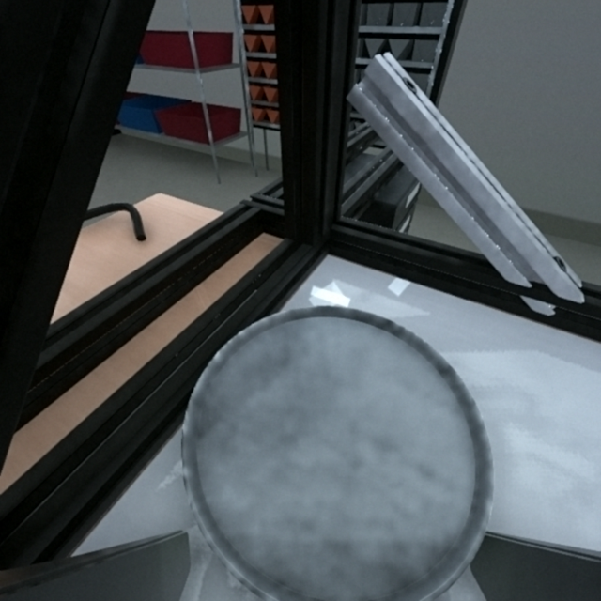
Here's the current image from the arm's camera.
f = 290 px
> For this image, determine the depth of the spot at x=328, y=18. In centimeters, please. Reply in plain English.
Close to 11.5 centimeters.
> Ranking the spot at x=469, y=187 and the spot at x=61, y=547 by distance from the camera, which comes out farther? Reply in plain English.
I'd go with the spot at x=469, y=187.
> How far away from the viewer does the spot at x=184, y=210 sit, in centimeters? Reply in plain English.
Somewhere near 25.0 centimeters.
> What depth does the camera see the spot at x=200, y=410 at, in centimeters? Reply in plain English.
I'd estimate 8.8 centimeters.
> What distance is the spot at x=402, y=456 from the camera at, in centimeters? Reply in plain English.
Estimated at 8.0 centimeters.
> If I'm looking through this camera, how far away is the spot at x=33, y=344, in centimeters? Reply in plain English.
About 6.0 centimeters.
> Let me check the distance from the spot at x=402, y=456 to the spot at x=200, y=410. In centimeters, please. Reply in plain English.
It's about 5.9 centimeters.
